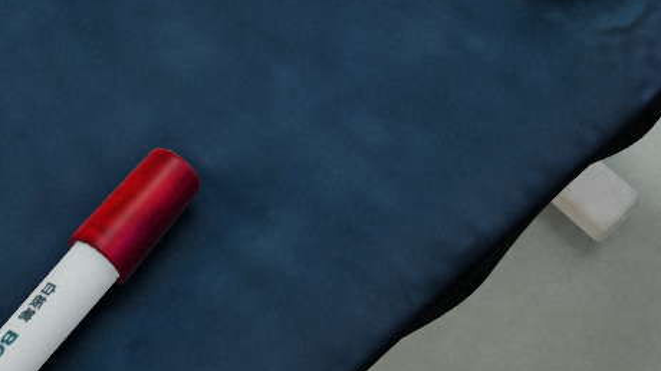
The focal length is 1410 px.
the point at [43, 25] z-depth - 471 millimeters.
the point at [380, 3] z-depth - 491 millimeters.
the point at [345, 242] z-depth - 446 millimeters.
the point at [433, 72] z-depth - 480 millimeters.
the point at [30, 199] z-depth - 440 millimeters.
